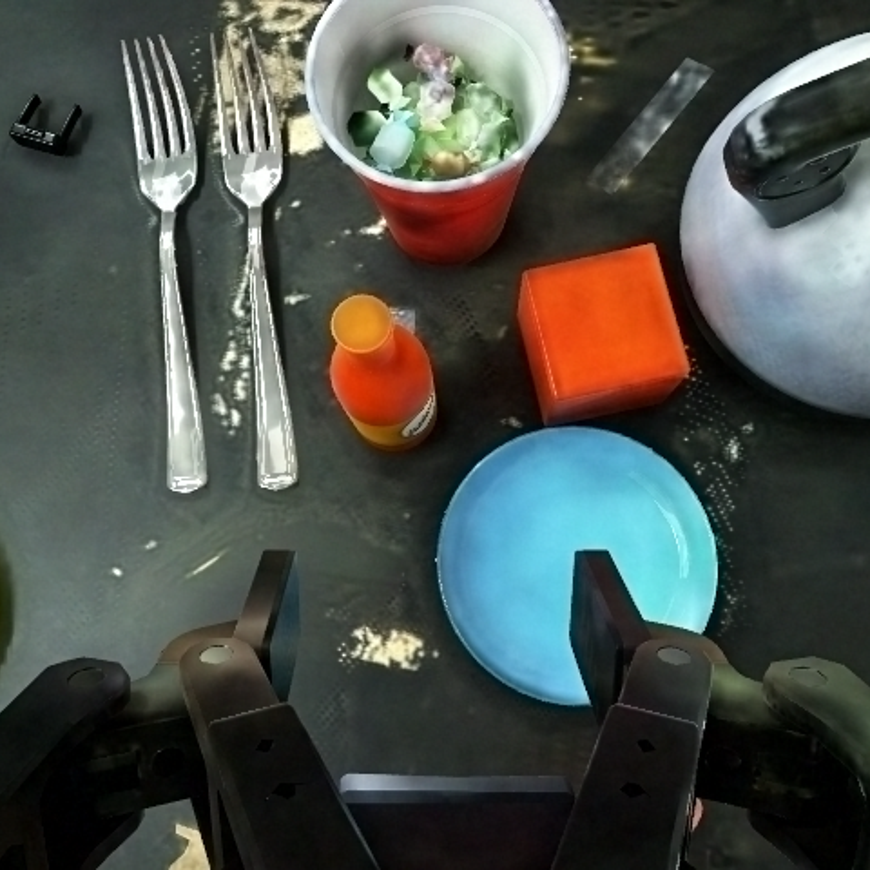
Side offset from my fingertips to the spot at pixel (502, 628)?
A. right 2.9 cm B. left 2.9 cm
A. right 2.9 cm
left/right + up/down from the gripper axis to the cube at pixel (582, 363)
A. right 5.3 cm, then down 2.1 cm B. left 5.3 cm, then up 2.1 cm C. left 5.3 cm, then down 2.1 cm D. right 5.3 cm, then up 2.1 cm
D. right 5.3 cm, then up 2.1 cm
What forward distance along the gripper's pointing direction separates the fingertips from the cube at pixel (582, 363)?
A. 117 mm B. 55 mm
A. 117 mm
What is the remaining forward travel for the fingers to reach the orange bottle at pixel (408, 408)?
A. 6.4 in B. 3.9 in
B. 3.9 in
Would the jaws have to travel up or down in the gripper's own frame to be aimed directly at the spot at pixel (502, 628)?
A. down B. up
A. down
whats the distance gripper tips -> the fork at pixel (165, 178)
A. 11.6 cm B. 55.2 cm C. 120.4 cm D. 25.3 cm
D. 25.3 cm
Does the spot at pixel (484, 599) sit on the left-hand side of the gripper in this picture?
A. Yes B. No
B. No
